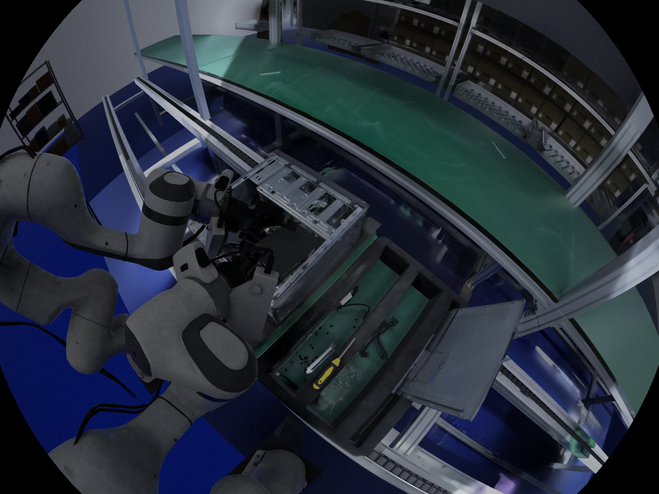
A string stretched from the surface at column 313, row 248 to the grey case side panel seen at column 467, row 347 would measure 0.472 metres.
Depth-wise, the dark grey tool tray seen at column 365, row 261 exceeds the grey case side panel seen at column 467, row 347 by 0.234 metres.
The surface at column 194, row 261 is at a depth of 0.316 metres.
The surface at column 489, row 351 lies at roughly 0.439 metres from the camera.
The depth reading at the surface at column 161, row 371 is 0.203 metres.
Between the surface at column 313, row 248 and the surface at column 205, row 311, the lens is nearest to the surface at column 205, row 311.
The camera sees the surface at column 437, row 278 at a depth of 0.733 metres.
